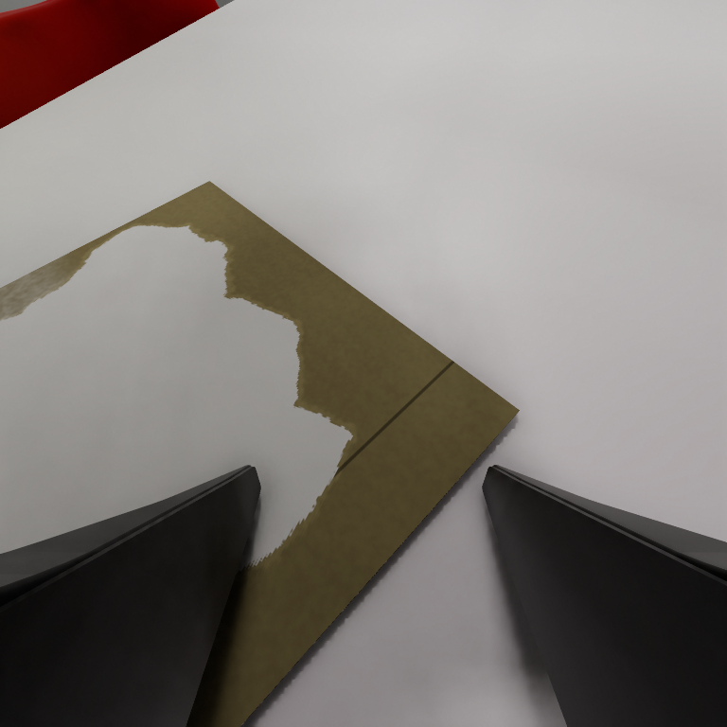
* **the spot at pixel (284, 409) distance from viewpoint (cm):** 12.8
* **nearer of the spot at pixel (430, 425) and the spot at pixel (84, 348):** spot at pixel (430, 425)
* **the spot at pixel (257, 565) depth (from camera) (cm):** 10.2
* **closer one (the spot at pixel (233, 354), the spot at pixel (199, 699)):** spot at pixel (199, 699)
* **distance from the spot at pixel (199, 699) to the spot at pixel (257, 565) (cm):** 3.1
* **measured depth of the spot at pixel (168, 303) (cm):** 16.1
